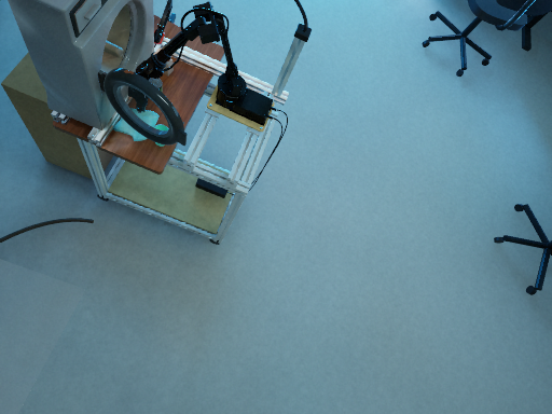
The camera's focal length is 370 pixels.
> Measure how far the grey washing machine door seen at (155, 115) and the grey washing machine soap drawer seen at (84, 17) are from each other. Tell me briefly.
Roughly 0.28 m in a straight line.
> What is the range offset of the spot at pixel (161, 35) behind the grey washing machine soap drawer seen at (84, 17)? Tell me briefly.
It's 0.52 m deeper.
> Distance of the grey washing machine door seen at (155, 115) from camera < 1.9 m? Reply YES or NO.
YES
